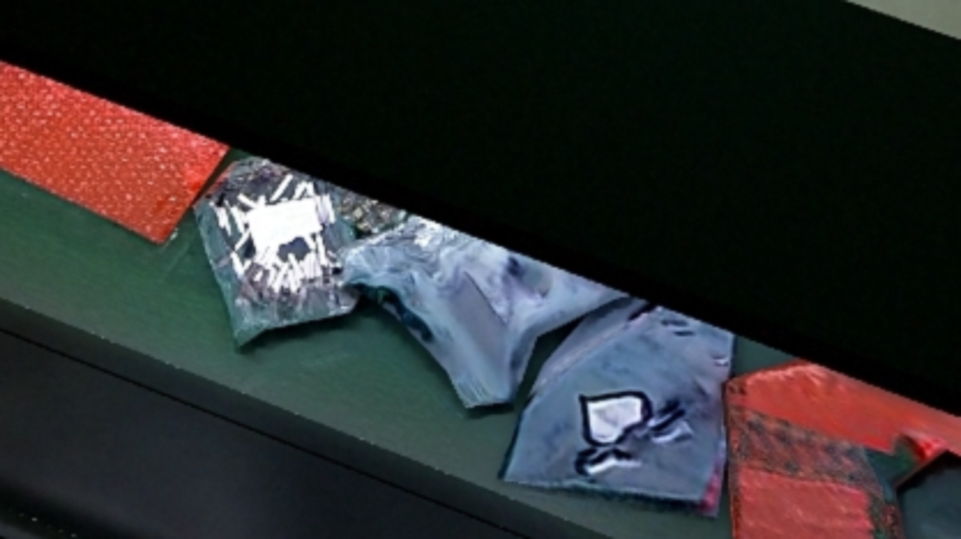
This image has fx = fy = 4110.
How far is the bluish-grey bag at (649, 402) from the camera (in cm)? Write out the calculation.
True span ≈ 18.8 cm
Endpoints: (535, 382), (723, 415)
Span in pixels = √((723 − 535)² + (415 − 382)²) = 191 px
Distance from the camera = focal length × true span / span in pixels = 4110 × 18.8 / 191 = 404.5 cm
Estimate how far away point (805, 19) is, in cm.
317.5
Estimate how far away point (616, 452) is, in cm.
397.6
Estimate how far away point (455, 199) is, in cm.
309.1
